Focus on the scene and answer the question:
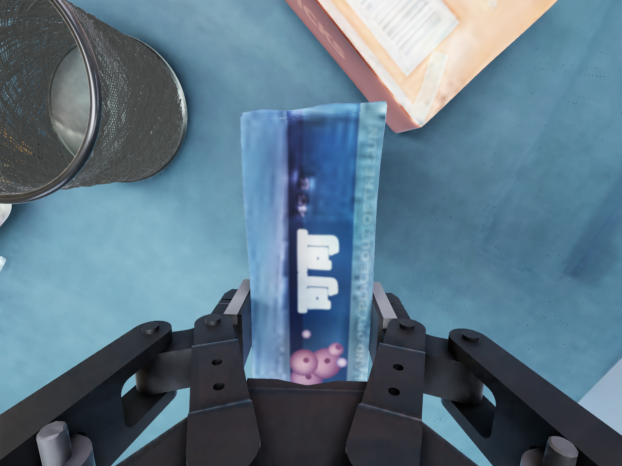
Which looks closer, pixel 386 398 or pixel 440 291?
pixel 386 398

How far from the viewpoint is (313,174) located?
0.119 m

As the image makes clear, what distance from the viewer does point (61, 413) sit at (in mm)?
71

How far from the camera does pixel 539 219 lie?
8.15 inches

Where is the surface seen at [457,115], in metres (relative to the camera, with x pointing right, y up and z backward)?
(0.086, 0.069, -0.195)

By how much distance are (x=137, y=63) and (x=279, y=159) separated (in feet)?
0.316

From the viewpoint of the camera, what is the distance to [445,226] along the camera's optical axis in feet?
0.691

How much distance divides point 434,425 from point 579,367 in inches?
4.27

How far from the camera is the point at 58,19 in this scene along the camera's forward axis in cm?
16.5

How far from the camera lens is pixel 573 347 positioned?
226mm

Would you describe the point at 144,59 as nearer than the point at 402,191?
Yes

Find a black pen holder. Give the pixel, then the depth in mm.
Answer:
[126,123], 145 mm

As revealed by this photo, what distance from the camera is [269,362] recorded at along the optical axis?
0.138 m

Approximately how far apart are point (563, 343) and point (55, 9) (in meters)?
0.350

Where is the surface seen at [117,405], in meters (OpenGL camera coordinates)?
(-0.050, -0.045, -0.086)

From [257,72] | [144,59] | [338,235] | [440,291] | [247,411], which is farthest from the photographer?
[440,291]

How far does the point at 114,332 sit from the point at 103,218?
84 millimetres

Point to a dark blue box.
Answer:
(314,332)

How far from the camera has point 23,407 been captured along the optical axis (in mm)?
72
